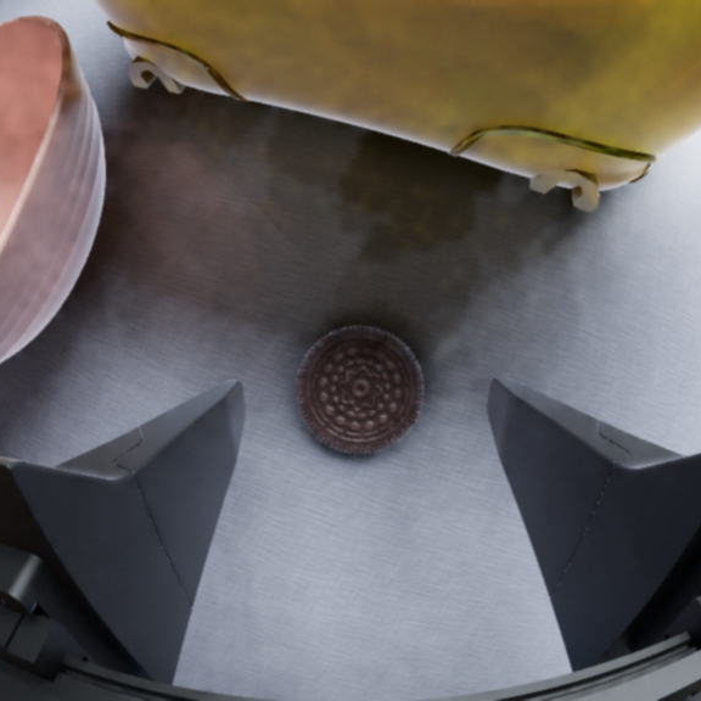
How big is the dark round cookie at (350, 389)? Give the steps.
True size ≈ 4.3 cm
Opposite edges: (295, 389), (424, 389)
Apparent size = 424 - 295 = 129 px
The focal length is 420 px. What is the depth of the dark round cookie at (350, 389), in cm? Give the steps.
Depth = focal length · true size / apparent size = 420 · 4.3 / 129 = 14.0 cm
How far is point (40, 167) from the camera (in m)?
0.08
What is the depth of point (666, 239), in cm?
15.3
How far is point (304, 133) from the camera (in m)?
0.16
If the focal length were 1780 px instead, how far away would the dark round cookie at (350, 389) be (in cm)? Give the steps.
Depth = focal length · true size / apparent size = 1780 · 4.3 / 129 = 59.3 cm
